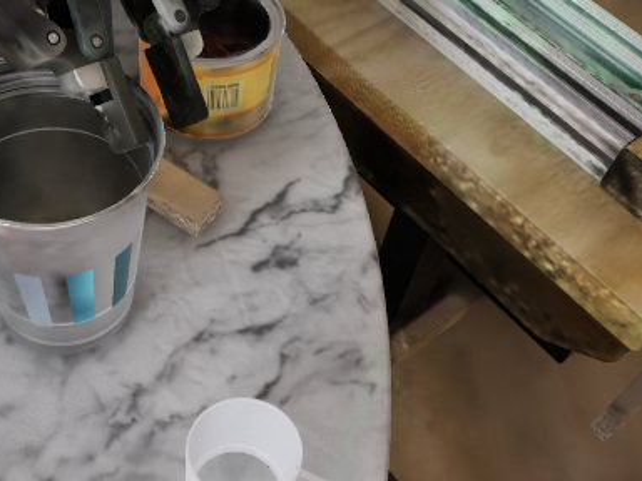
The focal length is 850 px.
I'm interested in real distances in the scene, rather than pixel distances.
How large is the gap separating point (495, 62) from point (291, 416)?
1.033ft

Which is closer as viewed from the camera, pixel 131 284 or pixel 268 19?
pixel 131 284

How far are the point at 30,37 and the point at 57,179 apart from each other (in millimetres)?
113

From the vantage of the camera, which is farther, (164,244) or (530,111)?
(530,111)

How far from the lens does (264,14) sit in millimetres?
516

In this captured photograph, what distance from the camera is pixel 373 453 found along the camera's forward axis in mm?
407

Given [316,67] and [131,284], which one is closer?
[131,284]

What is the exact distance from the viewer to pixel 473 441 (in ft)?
4.083

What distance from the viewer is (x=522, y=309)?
0.616 metres

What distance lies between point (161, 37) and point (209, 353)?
157 mm

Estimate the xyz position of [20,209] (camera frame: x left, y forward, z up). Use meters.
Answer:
(0.149, 0.416, 0.015)

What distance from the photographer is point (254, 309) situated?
0.445m

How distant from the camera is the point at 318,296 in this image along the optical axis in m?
0.456

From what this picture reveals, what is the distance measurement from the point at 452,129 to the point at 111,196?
0.268 metres

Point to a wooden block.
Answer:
(168, 197)

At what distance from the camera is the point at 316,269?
18.37 inches

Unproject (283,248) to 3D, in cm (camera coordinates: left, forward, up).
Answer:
(2.1, 47.2, -0.4)

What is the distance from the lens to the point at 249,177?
49.9 cm
